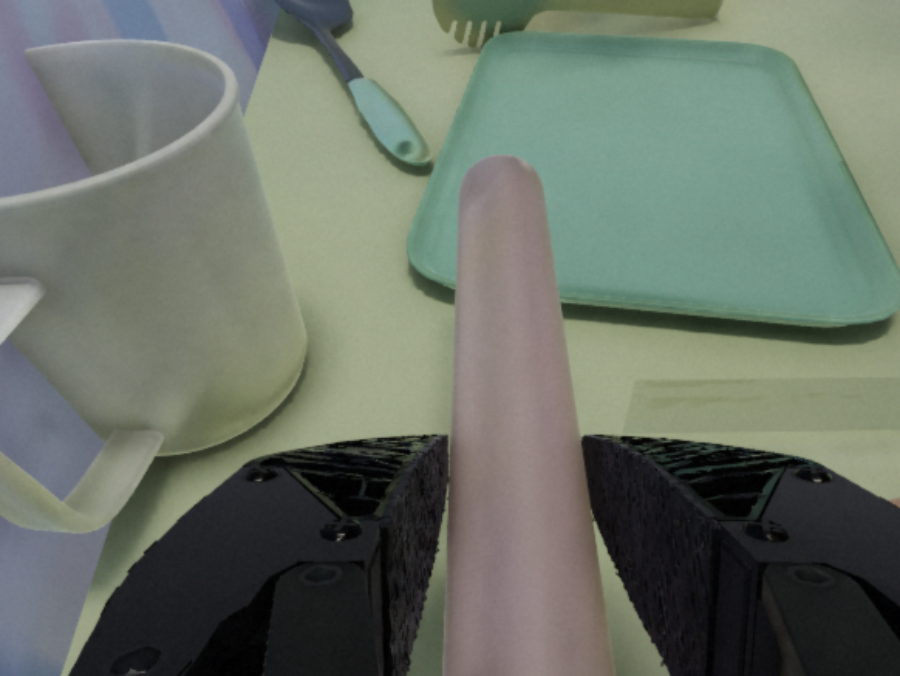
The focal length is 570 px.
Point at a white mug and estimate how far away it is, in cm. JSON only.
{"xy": [167, 294], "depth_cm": 15.5}
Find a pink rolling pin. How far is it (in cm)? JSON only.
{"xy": [523, 627], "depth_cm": 9.1}
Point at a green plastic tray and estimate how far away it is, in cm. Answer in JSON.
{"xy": [671, 214], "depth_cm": 29.7}
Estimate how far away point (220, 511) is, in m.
0.07
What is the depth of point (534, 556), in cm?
9.9
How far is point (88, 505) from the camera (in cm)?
16.4
